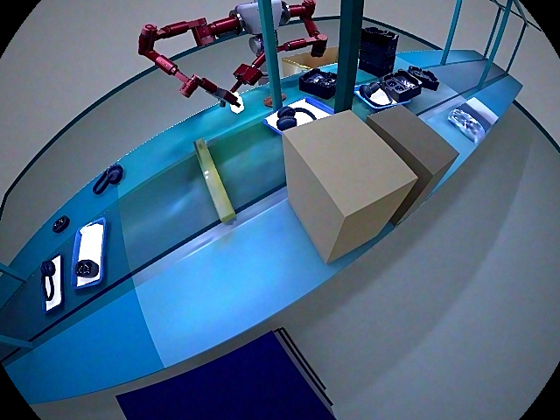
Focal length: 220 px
<question>Please tell me whether the dark navy headphones at [113, 173] or the cardboard box at [321, 179] is farther from the camera.
1) the dark navy headphones 2) the cardboard box</question>
<answer>1)</answer>
<question>For this image, determine the depth of the spot at [160, 404].
1) 80.3 in 2) 37.9 in 3) 17.9 in</question>
<answer>3)</answer>
<question>Is the spot at [169, 192] at a shallower depth than the spot at [328, 80]?
1) Yes 2) No</question>
<answer>1)</answer>
<question>Is the spot at [325, 397] at a shallower depth than the spot at [278, 48]?
1) Yes 2) No</question>
<answer>1)</answer>
<question>Please tell me the depth of the spot at [212, 151] as seen from the camera.
1) 77.4 in 2) 38.1 in</question>
<answer>2)</answer>
<question>What's the as-the-crow-flies distance from the cardboard box at [321, 179] to the dark navy headphones at [113, 173]?
1) 122.9 in 2) 42.3 in 3) 24.8 in 4) 72.1 in</question>
<answer>2)</answer>
